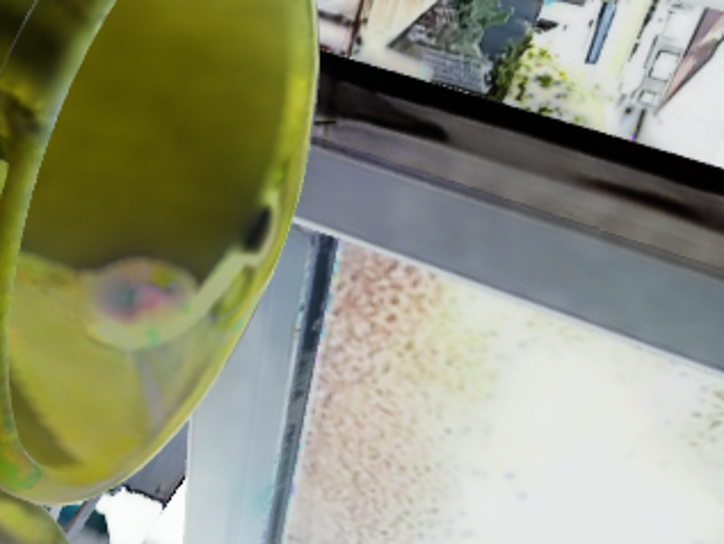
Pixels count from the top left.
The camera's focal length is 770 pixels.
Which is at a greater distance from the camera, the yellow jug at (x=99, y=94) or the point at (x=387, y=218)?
point at (x=387, y=218)

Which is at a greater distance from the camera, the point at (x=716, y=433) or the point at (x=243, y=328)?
point at (x=716, y=433)

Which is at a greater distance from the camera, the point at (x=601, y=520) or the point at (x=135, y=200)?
point at (x=601, y=520)

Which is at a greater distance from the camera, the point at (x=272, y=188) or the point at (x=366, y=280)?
point at (x=366, y=280)

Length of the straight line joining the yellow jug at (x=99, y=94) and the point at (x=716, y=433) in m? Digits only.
0.321

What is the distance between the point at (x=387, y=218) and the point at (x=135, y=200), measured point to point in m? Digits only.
0.120

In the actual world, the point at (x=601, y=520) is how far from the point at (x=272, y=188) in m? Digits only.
0.300

